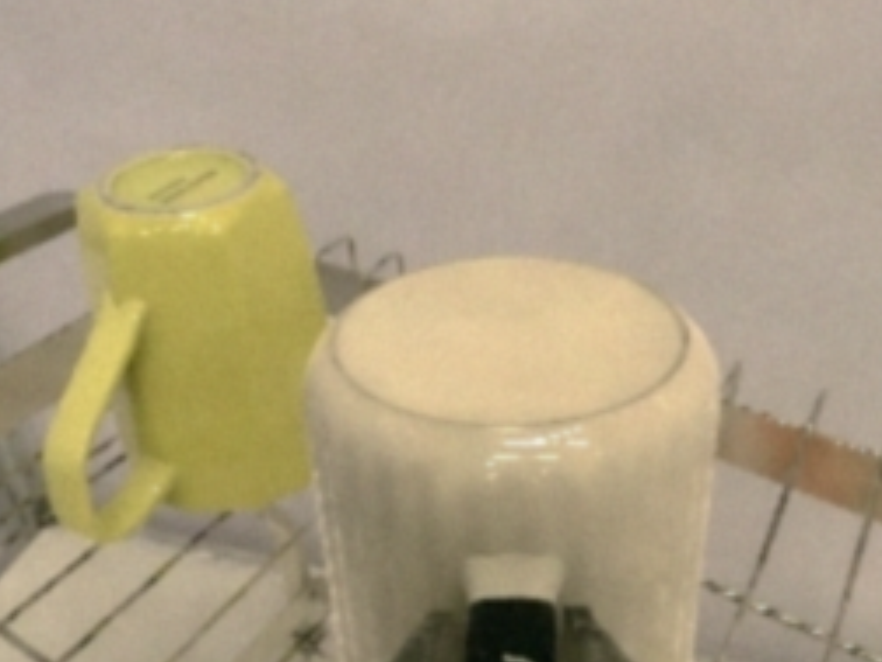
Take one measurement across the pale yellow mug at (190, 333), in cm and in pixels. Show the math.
Physical span ≈ 12.9 cm
Edges: (172, 507), (211, 144)
Span in the image = √((211 − 172)² + (507 − 144)²) = 365 px
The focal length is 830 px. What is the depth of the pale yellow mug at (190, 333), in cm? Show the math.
Depth = focal length × physical span ÷ span in the image = 830 × 12.9 ÷ 365 = 29.3 cm
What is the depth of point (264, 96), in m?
0.50
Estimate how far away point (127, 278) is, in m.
0.25
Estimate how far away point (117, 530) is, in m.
0.27
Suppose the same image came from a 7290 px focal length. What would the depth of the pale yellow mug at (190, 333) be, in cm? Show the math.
Depth = focal length × physical span ÷ span in the image = 7290 × 12.9 ÷ 365 = 257.6 cm
